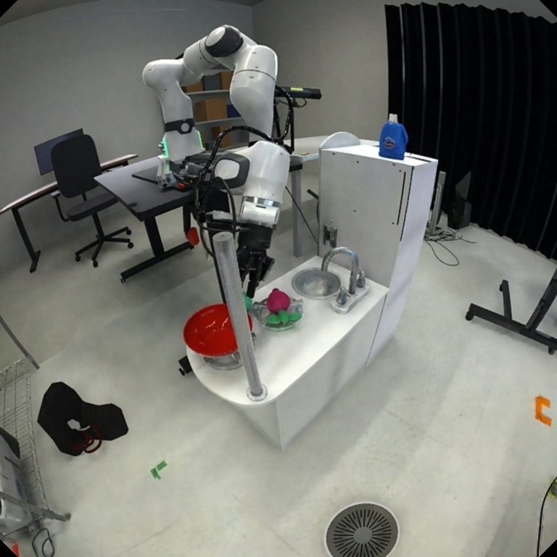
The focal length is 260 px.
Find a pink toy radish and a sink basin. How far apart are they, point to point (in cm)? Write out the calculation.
Pink toy radish: at (275, 304), depth ≈ 65.9 cm
Sink basin: at (307, 287), depth ≈ 87.5 cm
Difference in the image plane ≈ 11.2 cm
Depth difference = 87.5 - 65.9 = 21.6 cm
Distance = sqrt(difference in the image plane^2 + depth difference^2) = sqrt(11.2^2 + 21.6^2) = 24.3 cm
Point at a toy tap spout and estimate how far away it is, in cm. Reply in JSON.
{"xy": [333, 250], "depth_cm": 66.1}
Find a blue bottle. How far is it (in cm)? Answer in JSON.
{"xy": [397, 141], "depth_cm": 57.3}
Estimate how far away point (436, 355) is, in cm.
102.3
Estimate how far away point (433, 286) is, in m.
1.428
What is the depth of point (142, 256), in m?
1.940
